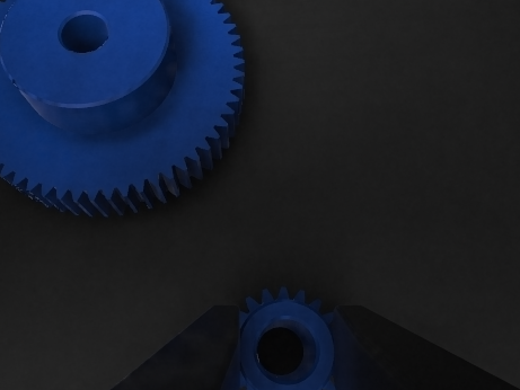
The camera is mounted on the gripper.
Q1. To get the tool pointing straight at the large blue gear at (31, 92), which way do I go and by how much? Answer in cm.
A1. Needs 4.4cm to the left and 3.7cm up to point at the large blue gear at (31, 92).

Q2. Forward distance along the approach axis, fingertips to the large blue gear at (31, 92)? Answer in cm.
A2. The large blue gear at (31, 92): 2.3cm.

